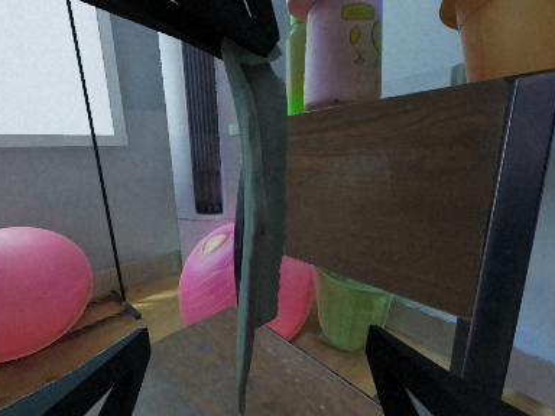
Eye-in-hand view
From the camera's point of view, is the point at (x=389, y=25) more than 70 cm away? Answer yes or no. yes
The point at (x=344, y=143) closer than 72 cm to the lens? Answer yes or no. yes
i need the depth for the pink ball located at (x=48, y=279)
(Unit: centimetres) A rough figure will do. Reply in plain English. 80 cm.
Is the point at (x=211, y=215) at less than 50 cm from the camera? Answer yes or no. no
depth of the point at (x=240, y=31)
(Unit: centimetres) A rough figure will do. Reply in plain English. It's about 10 cm away.
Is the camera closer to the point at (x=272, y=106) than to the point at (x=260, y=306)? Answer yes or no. yes
